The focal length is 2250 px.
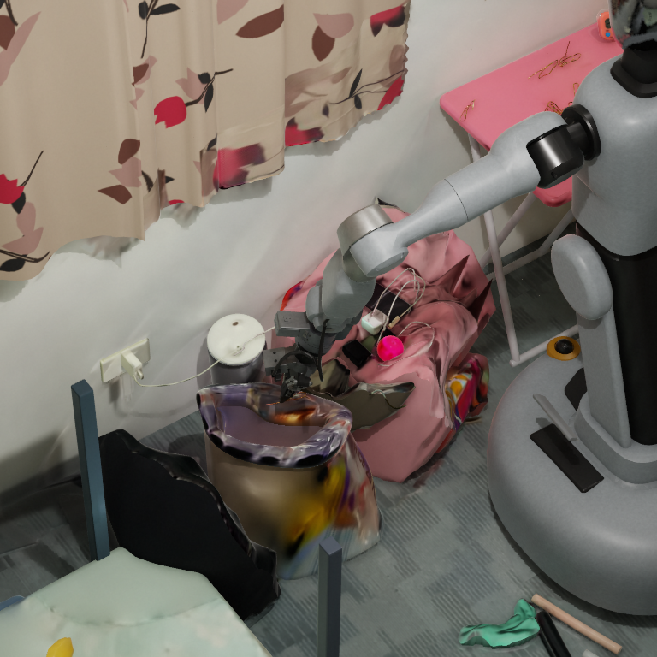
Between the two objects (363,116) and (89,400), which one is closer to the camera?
(89,400)

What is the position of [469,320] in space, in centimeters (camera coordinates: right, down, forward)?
(29.4, -1.7, 471.2)

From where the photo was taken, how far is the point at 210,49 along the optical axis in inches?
161.54

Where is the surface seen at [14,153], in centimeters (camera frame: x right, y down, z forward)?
(-55.2, -30.8, 396.6)

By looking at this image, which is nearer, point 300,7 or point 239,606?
point 300,7

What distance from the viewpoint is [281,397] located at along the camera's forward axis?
447.2cm

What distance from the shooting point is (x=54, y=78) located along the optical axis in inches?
155.78

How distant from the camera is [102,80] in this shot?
397.8 centimetres

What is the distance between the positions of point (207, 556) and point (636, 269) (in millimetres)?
997

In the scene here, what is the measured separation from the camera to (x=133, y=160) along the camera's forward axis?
4127 mm

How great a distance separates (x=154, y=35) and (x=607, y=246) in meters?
0.931

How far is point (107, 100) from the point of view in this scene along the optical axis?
13.158 ft

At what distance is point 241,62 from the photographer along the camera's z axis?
13.664 ft

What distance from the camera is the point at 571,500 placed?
446.9 centimetres

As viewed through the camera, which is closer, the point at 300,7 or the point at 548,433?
the point at 300,7

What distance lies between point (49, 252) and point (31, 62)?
45.5 centimetres

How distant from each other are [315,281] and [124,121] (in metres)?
0.859
